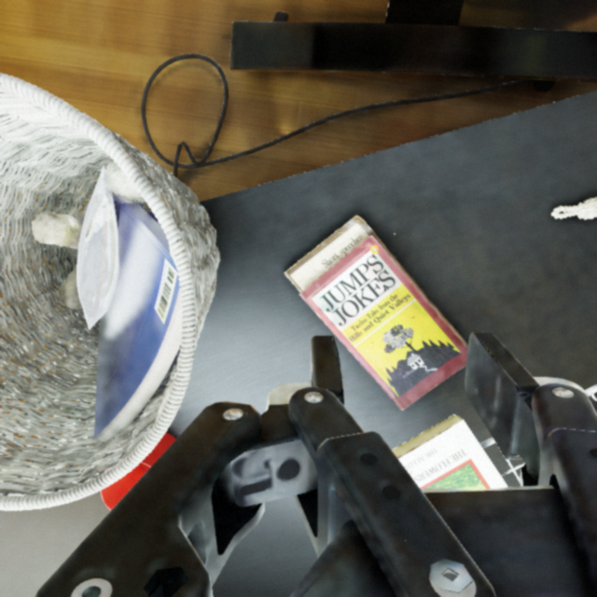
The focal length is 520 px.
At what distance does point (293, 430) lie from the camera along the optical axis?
0.381 feet

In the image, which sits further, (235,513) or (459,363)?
(459,363)

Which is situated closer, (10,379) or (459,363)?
(10,379)

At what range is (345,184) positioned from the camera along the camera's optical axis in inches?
22.19

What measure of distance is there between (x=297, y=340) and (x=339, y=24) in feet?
1.906

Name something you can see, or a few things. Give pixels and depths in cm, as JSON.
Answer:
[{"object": "beige rope", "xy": [588, 206], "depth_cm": 53.7}, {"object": "yellow paperback book", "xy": [373, 313], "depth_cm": 56.3}, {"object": "black cable", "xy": [278, 140], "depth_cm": 98.9}]

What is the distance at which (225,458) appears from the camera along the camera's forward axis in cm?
10.4

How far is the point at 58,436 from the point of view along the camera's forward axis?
0.412m

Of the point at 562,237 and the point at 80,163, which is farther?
the point at 562,237

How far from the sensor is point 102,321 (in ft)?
1.850

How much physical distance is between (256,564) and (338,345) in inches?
12.55

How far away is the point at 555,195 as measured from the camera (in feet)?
1.811

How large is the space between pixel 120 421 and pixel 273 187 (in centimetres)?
30.0

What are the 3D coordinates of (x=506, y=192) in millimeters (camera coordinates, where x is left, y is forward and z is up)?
(-223, 555, 114)

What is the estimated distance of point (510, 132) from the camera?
1.776 ft

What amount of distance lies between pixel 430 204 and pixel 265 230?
184 millimetres

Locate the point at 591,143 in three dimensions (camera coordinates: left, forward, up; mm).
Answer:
(-306, 538, 162)

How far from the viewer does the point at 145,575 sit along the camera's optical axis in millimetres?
73
